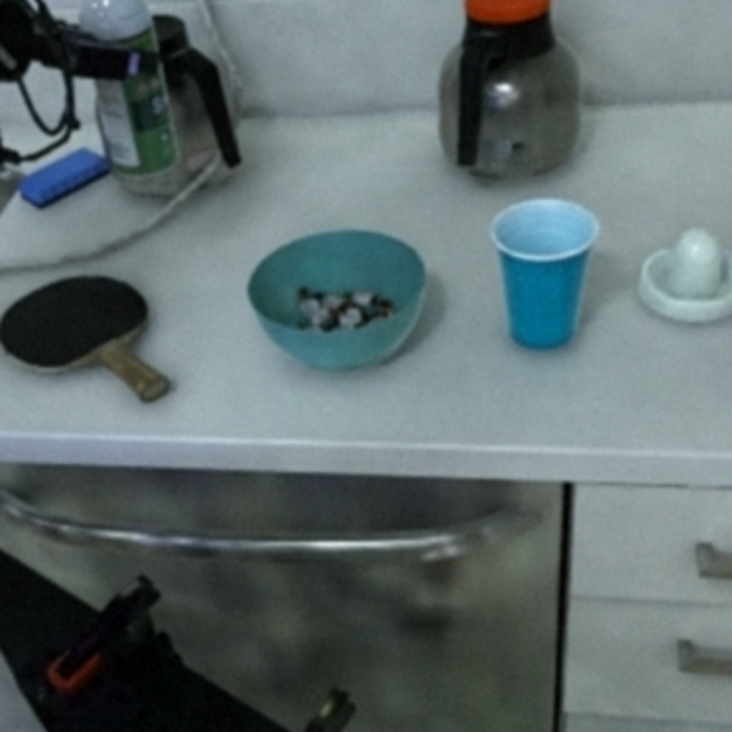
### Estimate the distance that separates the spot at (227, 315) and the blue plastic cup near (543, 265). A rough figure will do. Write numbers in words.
thirty-five centimetres

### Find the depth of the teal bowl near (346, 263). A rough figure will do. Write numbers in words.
one hundred thirteen centimetres

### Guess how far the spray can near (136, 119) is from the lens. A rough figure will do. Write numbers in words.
one hundred three centimetres

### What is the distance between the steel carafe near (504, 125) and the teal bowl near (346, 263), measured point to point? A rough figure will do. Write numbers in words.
twenty-five centimetres

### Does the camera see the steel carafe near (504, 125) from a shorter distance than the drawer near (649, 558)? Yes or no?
no

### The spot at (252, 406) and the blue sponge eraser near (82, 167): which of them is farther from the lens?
the blue sponge eraser near (82, 167)

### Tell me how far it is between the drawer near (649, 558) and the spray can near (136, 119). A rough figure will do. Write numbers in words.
sixty-two centimetres

